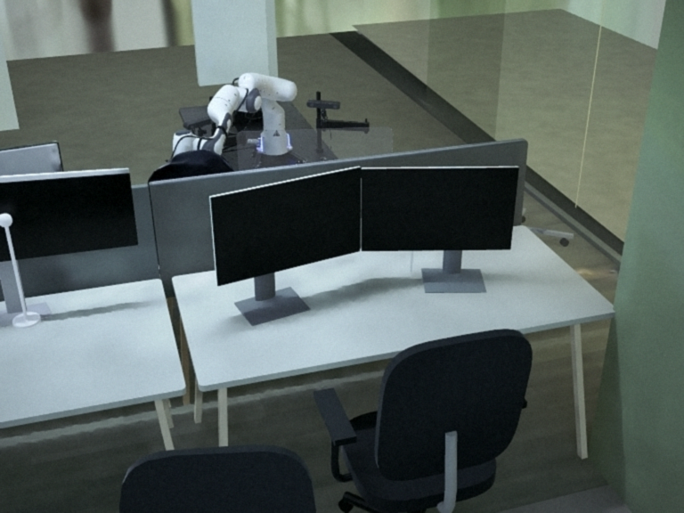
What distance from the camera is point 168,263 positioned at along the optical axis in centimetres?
349.4

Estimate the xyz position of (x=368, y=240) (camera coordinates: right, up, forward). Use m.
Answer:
(0.103, 0.061, 3.404)

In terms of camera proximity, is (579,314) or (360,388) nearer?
(579,314)

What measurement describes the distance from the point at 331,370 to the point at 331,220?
1.109 metres

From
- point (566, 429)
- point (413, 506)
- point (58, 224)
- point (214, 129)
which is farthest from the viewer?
point (214, 129)

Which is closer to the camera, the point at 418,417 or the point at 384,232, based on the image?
the point at 418,417

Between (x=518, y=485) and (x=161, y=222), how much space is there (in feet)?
5.779

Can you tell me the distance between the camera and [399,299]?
334.3 cm

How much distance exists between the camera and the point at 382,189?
3292mm

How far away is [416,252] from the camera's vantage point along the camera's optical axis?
368.6cm

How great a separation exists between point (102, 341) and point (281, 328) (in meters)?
0.641

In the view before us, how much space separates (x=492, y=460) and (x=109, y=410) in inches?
73.25

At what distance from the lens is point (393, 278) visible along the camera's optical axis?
11.454ft

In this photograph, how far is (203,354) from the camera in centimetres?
302.6

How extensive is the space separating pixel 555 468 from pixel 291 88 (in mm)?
2183

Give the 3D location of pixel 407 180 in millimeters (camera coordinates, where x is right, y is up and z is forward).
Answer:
(247, 287, 3273)

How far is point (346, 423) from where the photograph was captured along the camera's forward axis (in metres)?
2.728

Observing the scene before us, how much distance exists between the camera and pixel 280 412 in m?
3.883

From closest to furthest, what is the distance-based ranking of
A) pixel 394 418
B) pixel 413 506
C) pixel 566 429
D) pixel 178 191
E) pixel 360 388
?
1. pixel 394 418
2. pixel 413 506
3. pixel 178 191
4. pixel 566 429
5. pixel 360 388

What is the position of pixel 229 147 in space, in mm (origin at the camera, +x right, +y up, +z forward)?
(-594, 575, 4575)

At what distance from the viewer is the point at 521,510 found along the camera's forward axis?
3.340 metres

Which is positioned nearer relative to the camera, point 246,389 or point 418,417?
point 418,417

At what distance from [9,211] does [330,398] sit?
1317 millimetres
